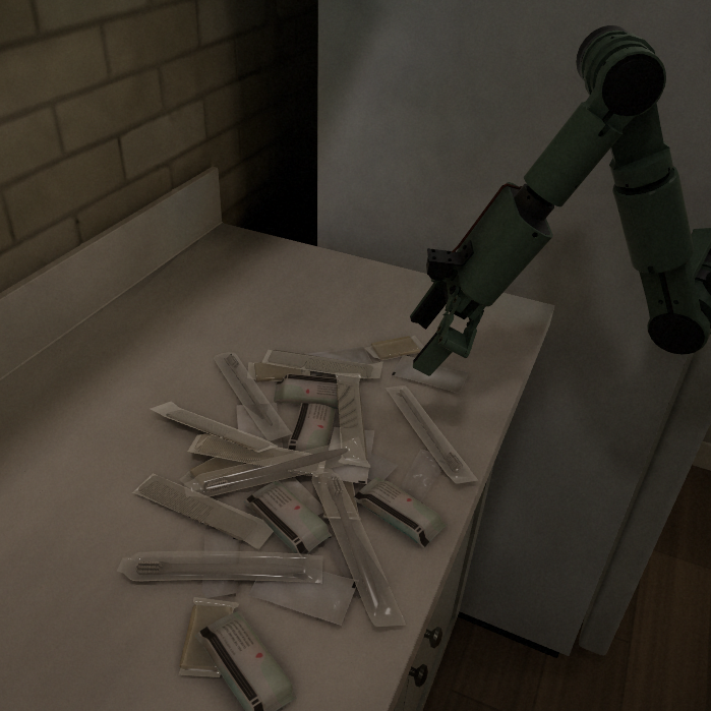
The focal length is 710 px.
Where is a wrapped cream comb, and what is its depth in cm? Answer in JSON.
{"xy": [371, 371], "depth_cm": 92.5}
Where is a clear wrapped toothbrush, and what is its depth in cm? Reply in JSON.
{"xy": [327, 456], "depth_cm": 77.3}
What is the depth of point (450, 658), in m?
1.616
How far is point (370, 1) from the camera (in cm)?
100.2
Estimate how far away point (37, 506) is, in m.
0.733
